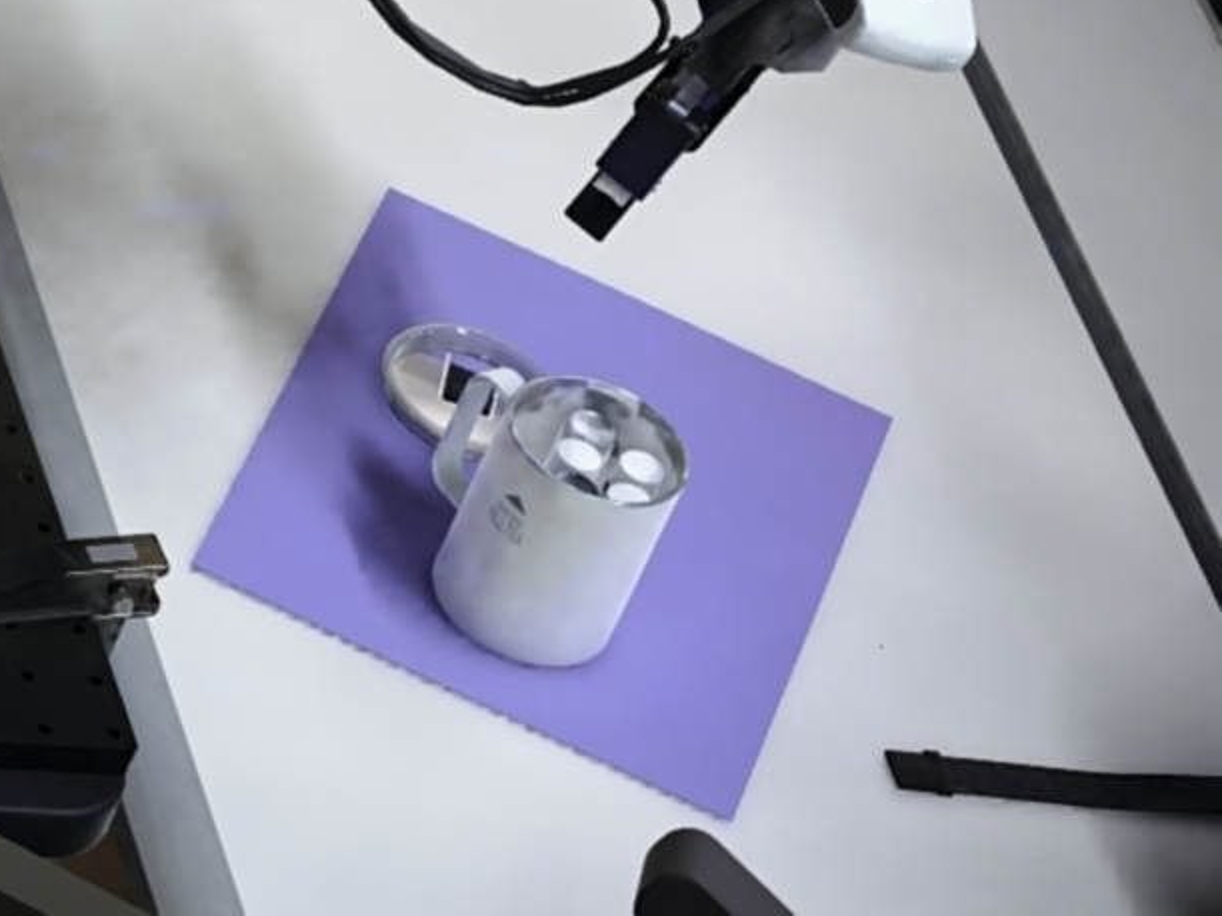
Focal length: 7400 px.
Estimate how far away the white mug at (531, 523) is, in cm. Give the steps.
Real span ≈ 12.7 cm
Opposite edges: (475, 639), (601, 380)
Span in the image = √((601 − 475)² + (639 − 380)²) = 288 px
Distance from the camera = focal length × real span ÷ span in the image = 7400 × 12.7 ÷ 288 = 326.3 cm
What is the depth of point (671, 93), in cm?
317.8
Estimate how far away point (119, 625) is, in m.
3.02
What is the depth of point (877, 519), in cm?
342.4
